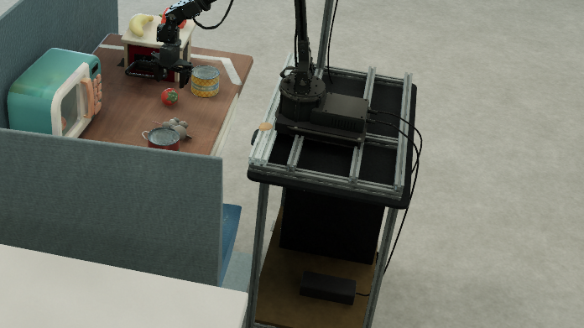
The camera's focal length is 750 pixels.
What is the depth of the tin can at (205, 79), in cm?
184.1
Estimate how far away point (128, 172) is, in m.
1.387
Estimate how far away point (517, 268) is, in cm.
233.3
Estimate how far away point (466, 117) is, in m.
3.060
